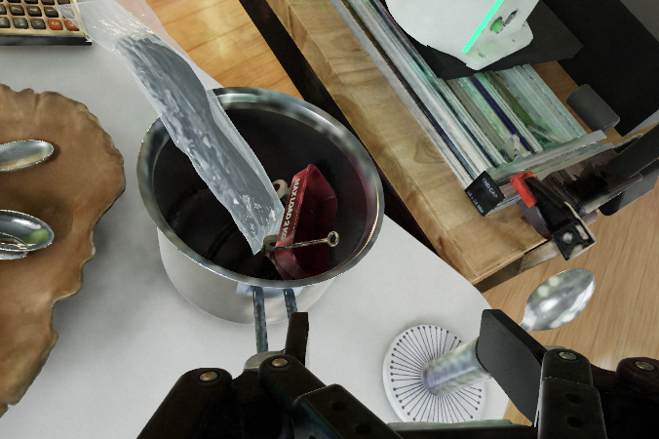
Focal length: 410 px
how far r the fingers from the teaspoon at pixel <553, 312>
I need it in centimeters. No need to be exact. 16 cm from the fingertips.
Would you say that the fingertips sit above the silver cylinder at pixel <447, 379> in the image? Yes.
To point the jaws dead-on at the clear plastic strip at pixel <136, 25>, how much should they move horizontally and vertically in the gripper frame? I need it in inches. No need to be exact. To line the gripper up with the clear plastic strip at pixel <136, 25> in its own frame, it should move 6 in to the left and 6 in up.
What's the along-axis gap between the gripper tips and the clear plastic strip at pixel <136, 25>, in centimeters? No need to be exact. Roughly 17 cm ahead of the tips.
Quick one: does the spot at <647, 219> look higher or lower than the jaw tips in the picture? In the picture, the spot at <647, 219> appears higher than the jaw tips.
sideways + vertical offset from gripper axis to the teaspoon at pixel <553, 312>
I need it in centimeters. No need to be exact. Aligning the claw with the teaspoon at pixel <553, 312> in the tool frame takes 13 cm to the right and 4 cm down.
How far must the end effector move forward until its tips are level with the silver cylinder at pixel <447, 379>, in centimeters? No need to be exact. 13 cm.
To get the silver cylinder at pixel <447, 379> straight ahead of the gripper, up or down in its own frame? To aim directly at the silver cylinder at pixel <447, 379>, the end effector must shift, in its own frame, down.
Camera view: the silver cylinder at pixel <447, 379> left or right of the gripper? Right, as far as I can tell.
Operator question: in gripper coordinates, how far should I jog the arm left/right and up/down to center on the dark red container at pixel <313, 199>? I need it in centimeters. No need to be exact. You'd move 3 cm to the left and 2 cm up.
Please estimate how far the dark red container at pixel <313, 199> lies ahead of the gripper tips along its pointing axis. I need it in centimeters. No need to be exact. 22 cm along the approach axis.
